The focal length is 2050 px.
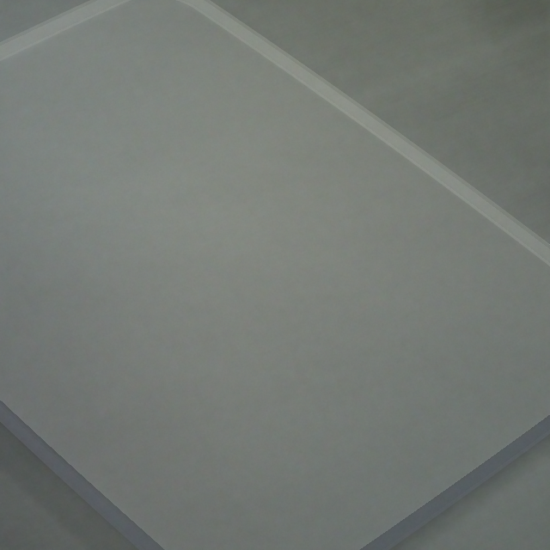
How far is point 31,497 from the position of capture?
2.224 ft

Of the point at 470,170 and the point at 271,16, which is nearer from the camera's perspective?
the point at 470,170

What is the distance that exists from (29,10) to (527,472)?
30.9cm

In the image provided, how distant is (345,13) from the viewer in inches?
34.42

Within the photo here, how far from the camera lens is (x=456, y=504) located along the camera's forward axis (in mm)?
685

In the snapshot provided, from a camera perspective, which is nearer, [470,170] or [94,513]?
[94,513]

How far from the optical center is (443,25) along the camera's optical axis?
2.860 feet

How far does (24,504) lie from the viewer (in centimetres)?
67.6

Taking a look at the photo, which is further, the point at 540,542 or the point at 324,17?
the point at 324,17

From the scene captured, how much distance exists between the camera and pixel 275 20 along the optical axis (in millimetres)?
868

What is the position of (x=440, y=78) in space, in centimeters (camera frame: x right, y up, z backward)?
(6.8, 8.1, -84.6)

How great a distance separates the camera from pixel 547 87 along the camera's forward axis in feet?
2.775

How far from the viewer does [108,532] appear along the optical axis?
0.669m

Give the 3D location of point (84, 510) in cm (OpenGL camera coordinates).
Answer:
(-6.3, -7.8, -67.5)

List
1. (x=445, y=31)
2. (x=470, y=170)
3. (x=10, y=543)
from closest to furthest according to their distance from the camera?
(x=10, y=543) → (x=470, y=170) → (x=445, y=31)

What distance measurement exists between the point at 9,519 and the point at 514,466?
0.562 feet

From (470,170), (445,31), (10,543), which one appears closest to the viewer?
(10,543)

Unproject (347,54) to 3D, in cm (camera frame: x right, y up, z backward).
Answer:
(3.0, 9.2, -85.4)

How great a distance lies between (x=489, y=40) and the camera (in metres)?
0.866

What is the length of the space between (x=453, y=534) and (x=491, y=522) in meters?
0.014

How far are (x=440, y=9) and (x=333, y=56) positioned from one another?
58 mm

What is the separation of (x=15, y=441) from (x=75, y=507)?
0.036 meters
